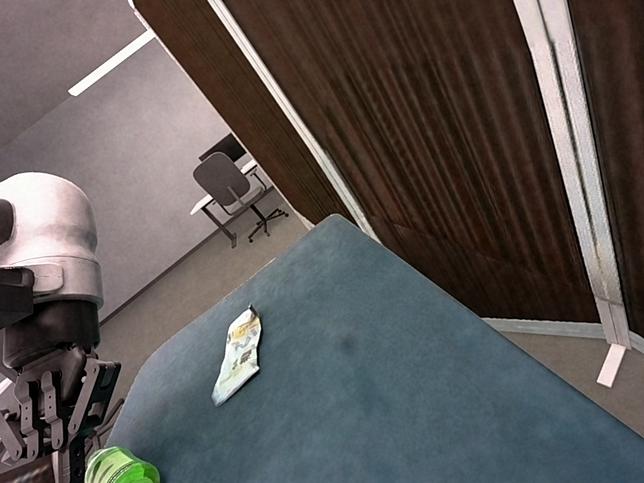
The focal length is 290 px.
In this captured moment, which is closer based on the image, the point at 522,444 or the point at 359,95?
the point at 522,444

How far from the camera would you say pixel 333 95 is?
27.77 inches

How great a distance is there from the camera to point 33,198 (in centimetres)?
32.9

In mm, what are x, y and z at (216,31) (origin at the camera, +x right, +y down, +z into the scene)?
(-289, -572, 779)

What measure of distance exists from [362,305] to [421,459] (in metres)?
0.218

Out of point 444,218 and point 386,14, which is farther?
point 444,218

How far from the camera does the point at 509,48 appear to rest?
1.622 ft

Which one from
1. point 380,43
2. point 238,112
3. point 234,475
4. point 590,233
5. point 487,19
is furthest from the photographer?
point 238,112

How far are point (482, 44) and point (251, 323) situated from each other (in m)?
0.679

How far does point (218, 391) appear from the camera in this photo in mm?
494

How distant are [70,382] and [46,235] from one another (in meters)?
0.162

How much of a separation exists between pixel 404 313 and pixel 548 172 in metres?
0.485

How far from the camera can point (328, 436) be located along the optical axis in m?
0.321

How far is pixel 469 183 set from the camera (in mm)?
699

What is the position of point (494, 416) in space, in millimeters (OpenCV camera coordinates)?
(149, 151, 247)

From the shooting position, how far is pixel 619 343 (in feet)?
2.628

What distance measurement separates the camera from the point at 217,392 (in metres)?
0.496
